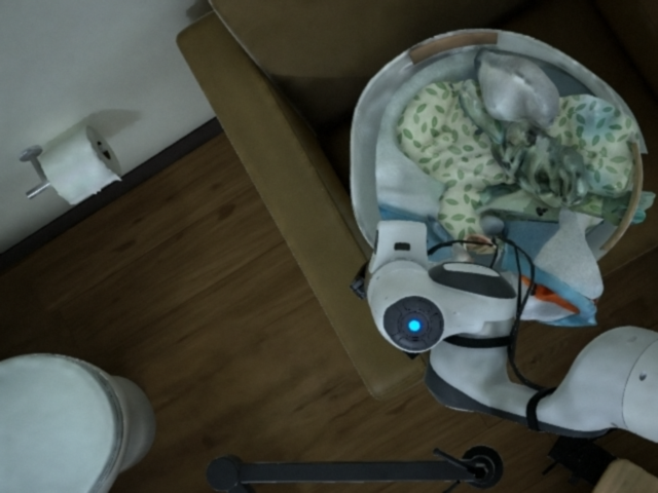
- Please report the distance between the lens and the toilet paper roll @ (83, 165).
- The camera is 1.90m from the toilet paper roll @ (83, 165).
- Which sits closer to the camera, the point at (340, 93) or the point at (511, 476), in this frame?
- The point at (340, 93) is nearer the lens.
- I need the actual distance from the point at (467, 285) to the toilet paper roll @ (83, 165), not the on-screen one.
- About 0.94m apart.
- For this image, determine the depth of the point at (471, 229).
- I'd estimate 1.51m.
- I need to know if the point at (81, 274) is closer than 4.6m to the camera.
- yep
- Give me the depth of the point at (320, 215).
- About 1.64m.
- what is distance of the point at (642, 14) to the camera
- Approximately 1.58m.
